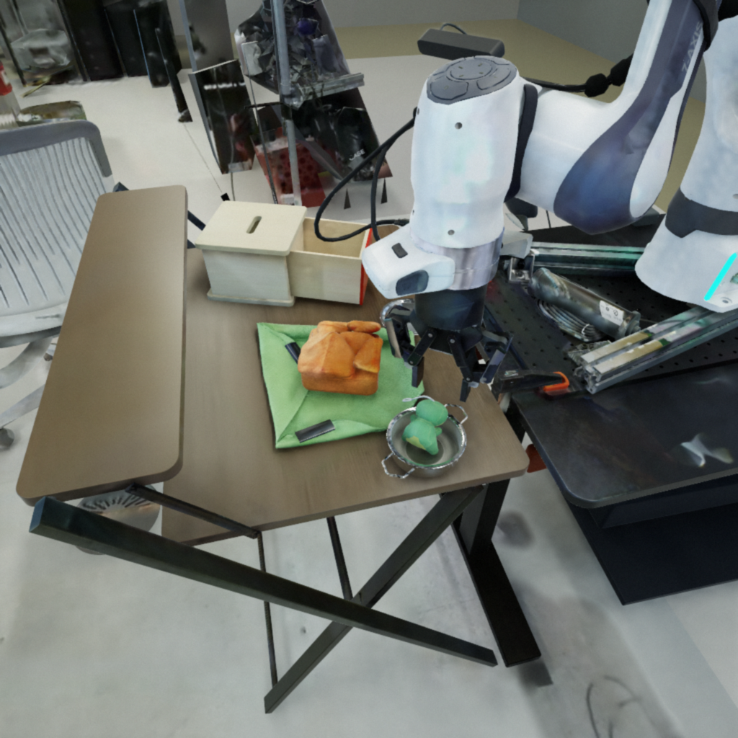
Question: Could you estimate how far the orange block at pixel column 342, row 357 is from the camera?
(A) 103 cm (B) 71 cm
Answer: (B)

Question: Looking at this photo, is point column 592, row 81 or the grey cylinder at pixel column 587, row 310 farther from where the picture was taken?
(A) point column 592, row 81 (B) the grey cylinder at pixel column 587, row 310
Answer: (B)

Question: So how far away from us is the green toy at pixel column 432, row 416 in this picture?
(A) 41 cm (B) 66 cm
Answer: (B)

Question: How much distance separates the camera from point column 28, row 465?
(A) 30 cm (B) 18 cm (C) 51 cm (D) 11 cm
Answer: (C)

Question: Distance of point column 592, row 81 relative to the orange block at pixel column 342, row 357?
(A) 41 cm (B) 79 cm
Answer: (A)

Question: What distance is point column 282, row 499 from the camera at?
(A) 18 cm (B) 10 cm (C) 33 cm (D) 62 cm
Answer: (D)

